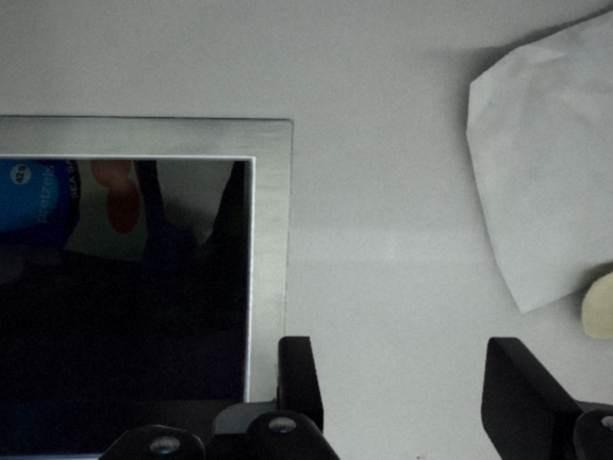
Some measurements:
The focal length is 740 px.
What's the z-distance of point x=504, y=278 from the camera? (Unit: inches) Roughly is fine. ~14 inches
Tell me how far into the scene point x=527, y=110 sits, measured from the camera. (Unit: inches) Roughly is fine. ~13 inches
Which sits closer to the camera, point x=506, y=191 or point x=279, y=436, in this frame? Point x=279, y=436
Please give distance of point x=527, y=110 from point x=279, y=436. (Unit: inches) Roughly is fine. ~10 inches
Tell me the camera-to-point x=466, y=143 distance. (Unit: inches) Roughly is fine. ~13 inches
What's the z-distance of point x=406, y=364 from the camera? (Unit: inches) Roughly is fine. ~14 inches
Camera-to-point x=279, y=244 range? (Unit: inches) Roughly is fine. ~13 inches
